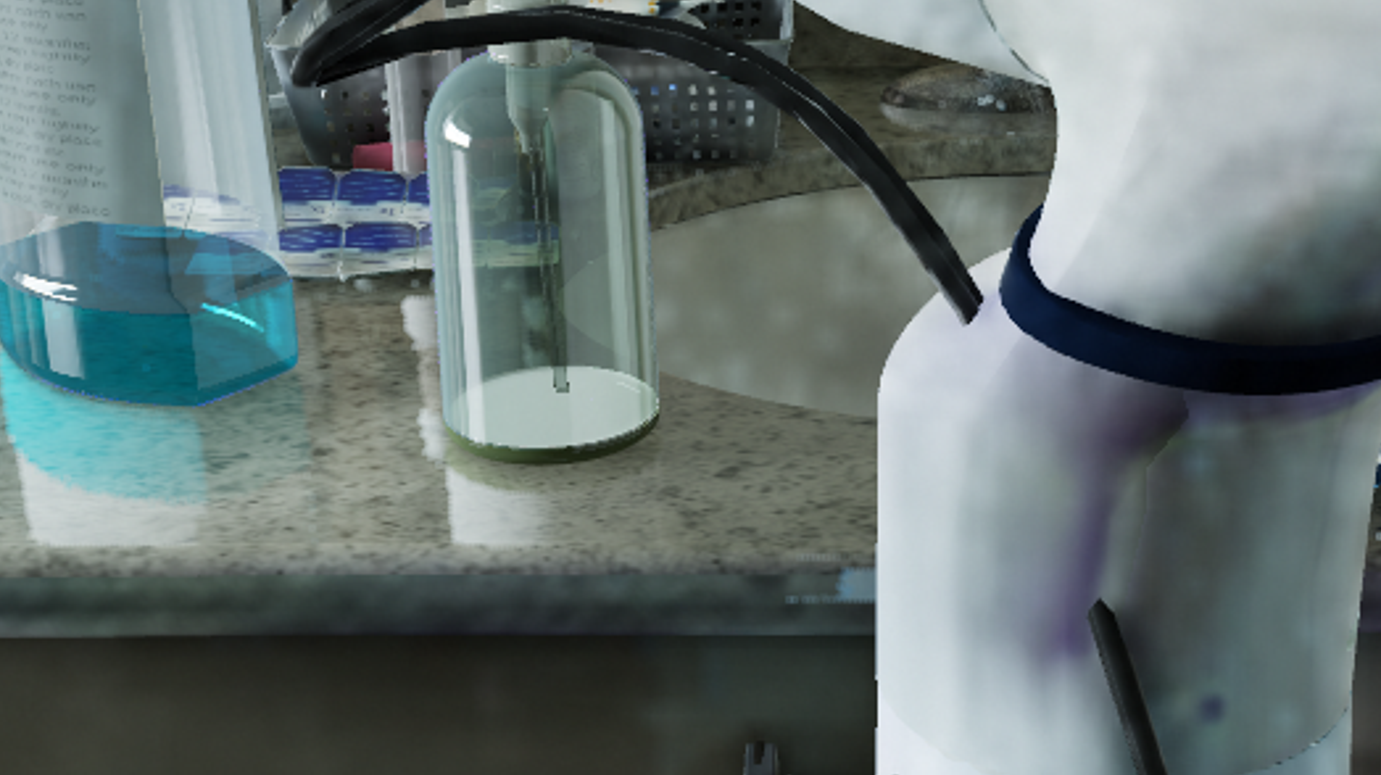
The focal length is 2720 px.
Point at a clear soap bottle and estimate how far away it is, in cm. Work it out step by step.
Location: (554, 291)
Edge pixels: (530, 66), (553, 463)
Apparent span = √((553 - 530)² + (463 - 66)²) = 398 px
Real span ≈ 13.2 cm
Distance = focal length · real span / apparent span = 2720 · 13.2 / 398 = 90.2 cm
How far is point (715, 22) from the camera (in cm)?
133.3
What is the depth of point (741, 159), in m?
1.22
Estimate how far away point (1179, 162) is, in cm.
50.4
